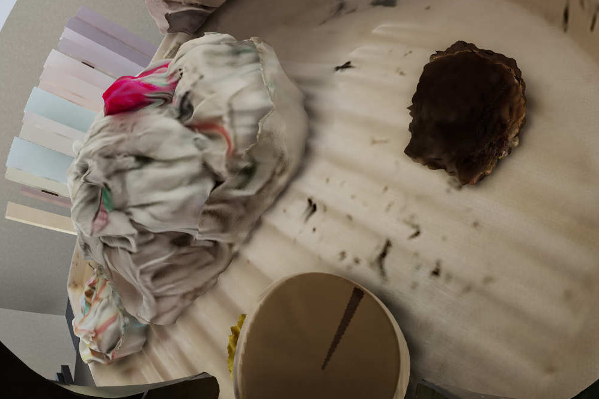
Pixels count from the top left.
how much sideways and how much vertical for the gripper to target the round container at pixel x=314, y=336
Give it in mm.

1 millimeter to the right and 11 millimeters up

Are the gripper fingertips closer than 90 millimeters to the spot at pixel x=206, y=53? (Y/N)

N

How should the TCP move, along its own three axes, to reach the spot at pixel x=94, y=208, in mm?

168 millimeters to the left, 39 millimeters up and 93 millimeters forward

